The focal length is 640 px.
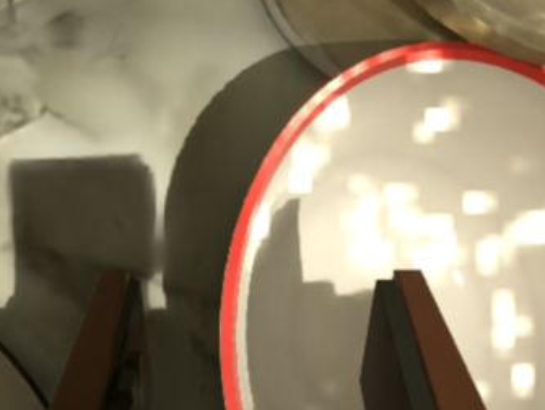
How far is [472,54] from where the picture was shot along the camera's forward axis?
0.452 feet

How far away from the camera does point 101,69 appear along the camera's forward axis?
163mm

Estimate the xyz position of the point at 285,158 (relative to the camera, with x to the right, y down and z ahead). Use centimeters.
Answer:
(0.2, -0.8, 11.7)

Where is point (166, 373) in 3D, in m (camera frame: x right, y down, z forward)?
(-0.026, 0.041, 0.158)

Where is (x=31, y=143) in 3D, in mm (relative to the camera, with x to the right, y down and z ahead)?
(-59, -15, 152)

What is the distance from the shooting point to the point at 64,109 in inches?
6.18

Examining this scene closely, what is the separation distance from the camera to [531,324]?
17.9cm

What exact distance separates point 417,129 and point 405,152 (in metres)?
0.011

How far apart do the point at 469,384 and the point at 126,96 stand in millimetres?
113

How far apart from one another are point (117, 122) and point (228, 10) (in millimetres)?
48

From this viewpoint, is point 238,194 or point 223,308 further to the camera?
point 238,194

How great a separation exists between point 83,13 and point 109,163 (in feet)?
0.132

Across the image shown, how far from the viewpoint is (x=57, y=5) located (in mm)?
160

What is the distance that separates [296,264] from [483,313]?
0.058 metres

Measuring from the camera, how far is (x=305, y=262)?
0.549 feet

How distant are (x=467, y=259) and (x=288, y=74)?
0.073 metres

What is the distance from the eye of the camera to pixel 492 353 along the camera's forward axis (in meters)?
0.182

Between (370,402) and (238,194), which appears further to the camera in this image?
(238,194)

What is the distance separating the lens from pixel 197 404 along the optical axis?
6.31 inches

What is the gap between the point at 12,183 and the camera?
14.9cm
